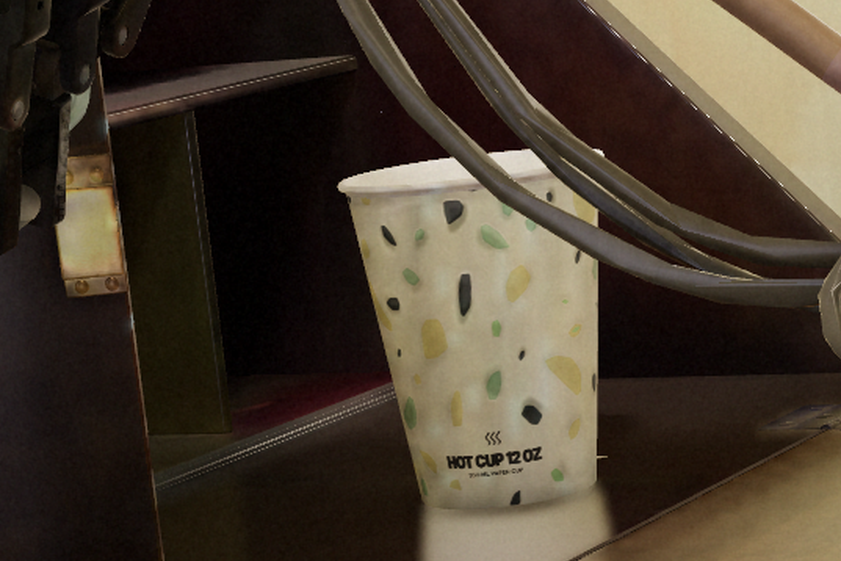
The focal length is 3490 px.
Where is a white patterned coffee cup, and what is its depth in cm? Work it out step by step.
Position in the image: (495, 378)
Endpoints: (386, 355), (597, 298)
Apparent span = sqrt((597 - 386)^2 + (355 - 298)^2) = 219 px
Physical span: about 7.3 cm
Distance from the camera = focal length * physical span / apparent span = 3490 * 7.3 / 219 = 116.3 cm
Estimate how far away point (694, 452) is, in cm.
122.0
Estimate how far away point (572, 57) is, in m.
1.38
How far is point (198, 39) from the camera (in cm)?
145.4
